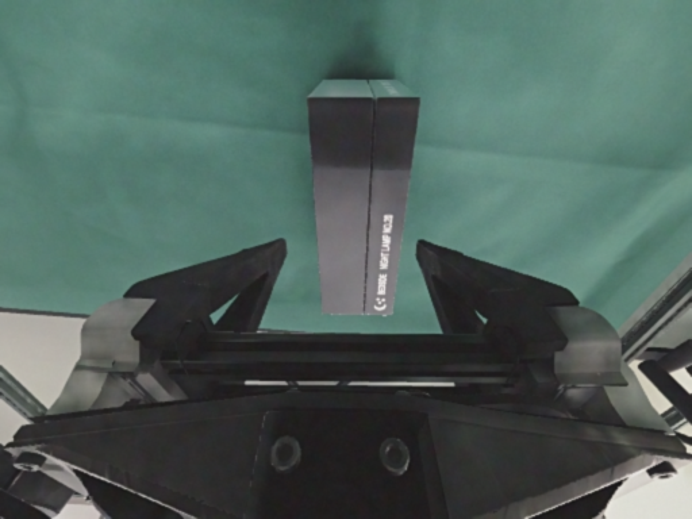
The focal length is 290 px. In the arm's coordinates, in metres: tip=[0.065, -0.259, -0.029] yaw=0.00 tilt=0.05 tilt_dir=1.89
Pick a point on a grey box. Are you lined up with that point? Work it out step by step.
Grey box: pixel (349, 172)
Spot straight below the gripper: (350, 229)
Error right in the image: about -0.001 m
Error up in the image: about 0.034 m
Image right, in the arm's axes = (cos(yaw), sin(yaw)) = (cos(0.00), sin(0.00)) = (1.000, 0.000)
Image up, in the arm's axes = (-sin(yaw), cos(yaw)) = (0.000, 1.000)
Move = error right * image right + error up * image up = -0.001 * (1.000, 0.000) + 0.034 * (0.000, 1.000) = (-0.001, 0.034) m
Target = tip + move = (0.065, -0.259) + (-0.001, 0.034) = (0.064, -0.225) m
Length of the move = sqrt((-0.001)^2 + 0.034^2) = 0.034 m
Lined up (within 0.02 m)? 0.034 >= 0.02, so no
